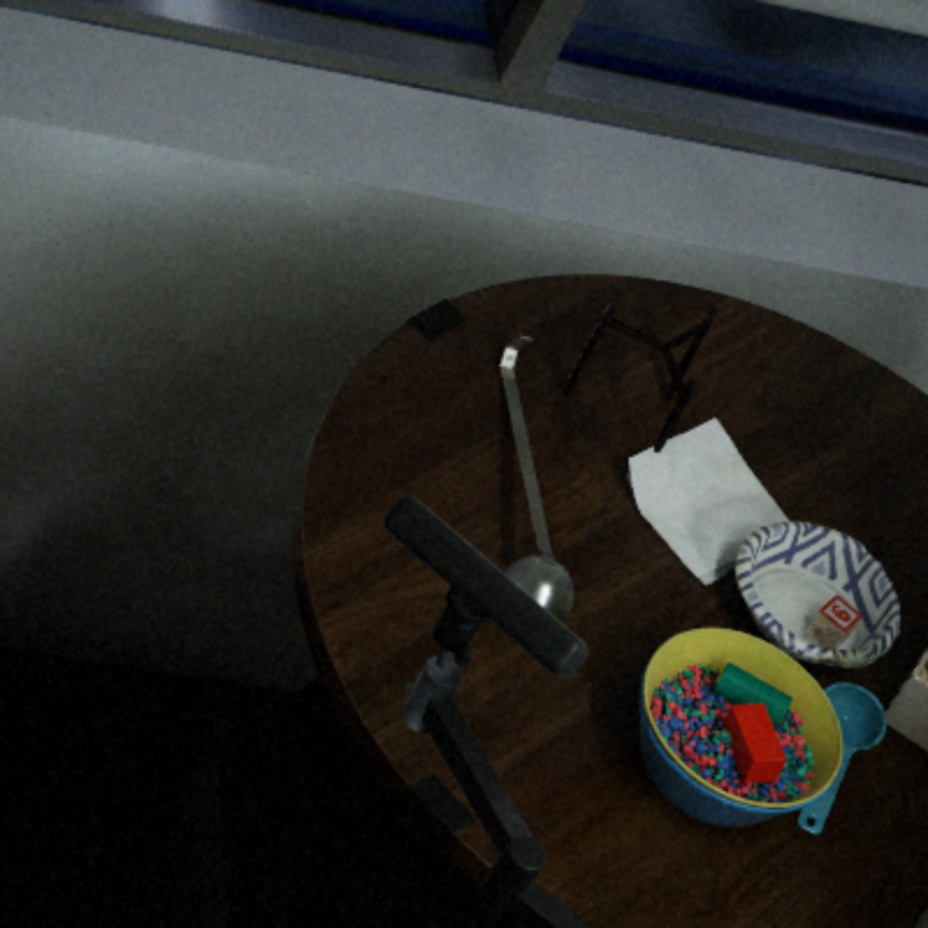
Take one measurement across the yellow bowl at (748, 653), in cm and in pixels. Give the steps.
Real size: about 17.5 cm
Edges: (652, 658), (833, 779)
Size in pixels = sqrt((833 - 652)^2 + (779 - 658)^2) = 218 px
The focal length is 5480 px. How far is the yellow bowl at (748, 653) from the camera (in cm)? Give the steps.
Distance from the camera = focal length * real size / size in pixels = 5480 * 17.5 / 218 = 439.9 cm
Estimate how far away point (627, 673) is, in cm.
447.5
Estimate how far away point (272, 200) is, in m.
5.019
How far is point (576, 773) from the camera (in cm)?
438.1
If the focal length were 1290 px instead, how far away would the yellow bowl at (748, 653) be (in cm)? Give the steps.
Distance from the camera = focal length * real size / size in pixels = 1290 * 17.5 / 218 = 103.6 cm
